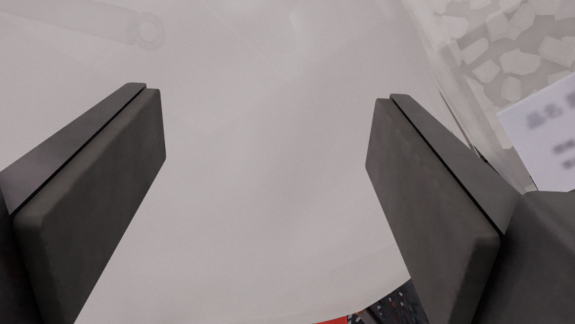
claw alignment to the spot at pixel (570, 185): 11.4cm to the right; 4.2cm down
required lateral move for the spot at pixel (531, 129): right
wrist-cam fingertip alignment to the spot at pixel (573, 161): 11.1cm to the right; 3.2cm down
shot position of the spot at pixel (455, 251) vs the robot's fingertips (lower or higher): lower
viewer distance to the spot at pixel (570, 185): 14.8cm
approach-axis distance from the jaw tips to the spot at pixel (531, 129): 4.6cm
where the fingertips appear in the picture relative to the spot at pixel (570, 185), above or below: above
